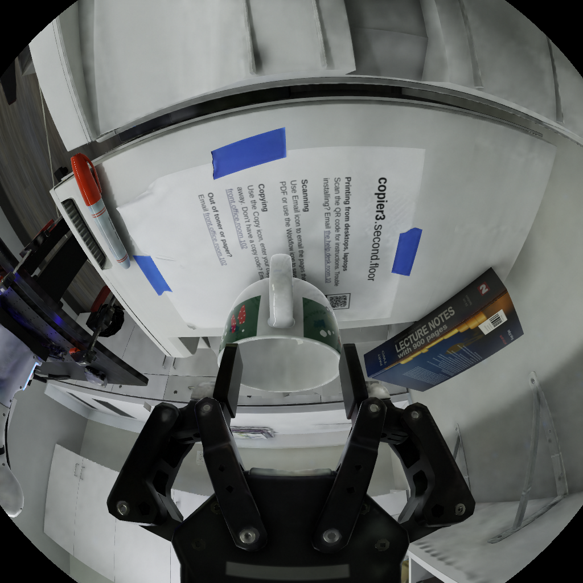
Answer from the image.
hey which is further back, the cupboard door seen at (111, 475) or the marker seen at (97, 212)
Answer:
The cupboard door is the more distant one.
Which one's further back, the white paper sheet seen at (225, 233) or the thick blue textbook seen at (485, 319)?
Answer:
I think the thick blue textbook.
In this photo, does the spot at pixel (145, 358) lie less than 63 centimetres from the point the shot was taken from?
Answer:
No
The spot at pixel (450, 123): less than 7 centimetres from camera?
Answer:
No
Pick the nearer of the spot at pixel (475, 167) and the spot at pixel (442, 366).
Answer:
The spot at pixel (475, 167).
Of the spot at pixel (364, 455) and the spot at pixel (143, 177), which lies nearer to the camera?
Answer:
the spot at pixel (364, 455)
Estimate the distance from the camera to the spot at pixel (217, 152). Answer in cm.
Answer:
Depth: 17 centimetres.
